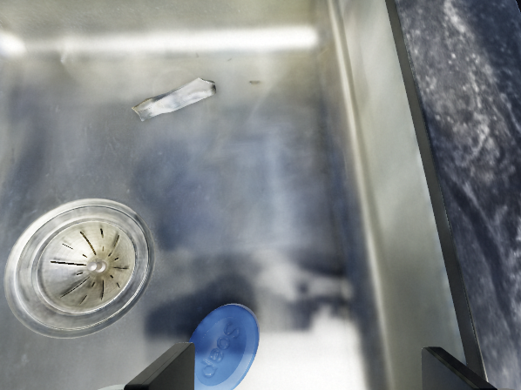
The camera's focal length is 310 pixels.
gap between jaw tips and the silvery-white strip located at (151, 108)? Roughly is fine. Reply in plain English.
Measured from the fingertips, the silvery-white strip is 31 cm away.
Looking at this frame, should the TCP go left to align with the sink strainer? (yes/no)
Yes.
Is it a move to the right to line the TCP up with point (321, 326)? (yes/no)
Yes.
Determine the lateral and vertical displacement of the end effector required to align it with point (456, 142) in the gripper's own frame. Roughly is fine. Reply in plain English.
In the end effector's frame, pointing the fingers straight at point (456, 142) calls for a shift of 9 cm right and 11 cm up.
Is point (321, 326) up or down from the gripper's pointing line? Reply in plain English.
For pointing at point (321, 326), the required vertical shift in gripper coordinates is down.
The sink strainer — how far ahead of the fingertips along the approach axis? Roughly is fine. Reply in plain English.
The approach-axis offset between the TCP and the sink strainer is 18 cm.
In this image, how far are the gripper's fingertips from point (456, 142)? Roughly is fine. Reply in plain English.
The separation between the fingertips and point (456, 142) measures 15 cm.
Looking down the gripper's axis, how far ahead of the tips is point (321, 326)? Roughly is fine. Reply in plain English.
Moving straight along its axis, the tool tip reaches the level of point (321, 326) after 16 cm.
